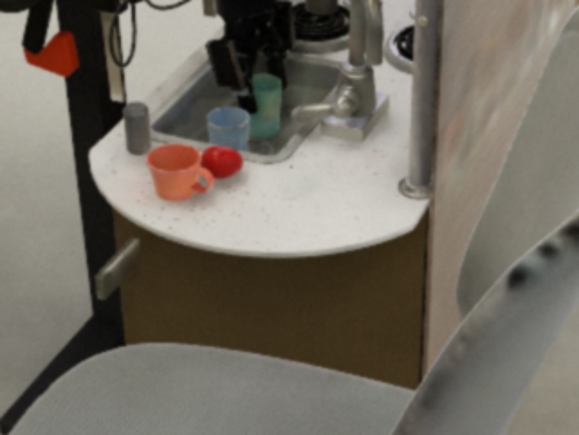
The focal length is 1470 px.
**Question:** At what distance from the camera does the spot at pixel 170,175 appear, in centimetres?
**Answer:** 153

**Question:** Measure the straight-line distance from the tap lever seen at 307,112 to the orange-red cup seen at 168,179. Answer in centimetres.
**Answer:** 20

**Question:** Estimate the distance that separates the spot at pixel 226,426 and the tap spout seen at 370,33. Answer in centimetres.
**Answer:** 44

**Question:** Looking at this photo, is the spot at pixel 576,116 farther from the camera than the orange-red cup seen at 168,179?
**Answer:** No.

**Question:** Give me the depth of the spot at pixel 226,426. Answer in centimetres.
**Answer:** 140

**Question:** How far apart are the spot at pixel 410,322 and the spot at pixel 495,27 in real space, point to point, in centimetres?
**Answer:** 34

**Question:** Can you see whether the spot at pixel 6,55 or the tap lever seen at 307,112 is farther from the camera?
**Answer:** spot at pixel 6,55

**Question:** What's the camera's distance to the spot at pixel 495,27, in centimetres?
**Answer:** 162

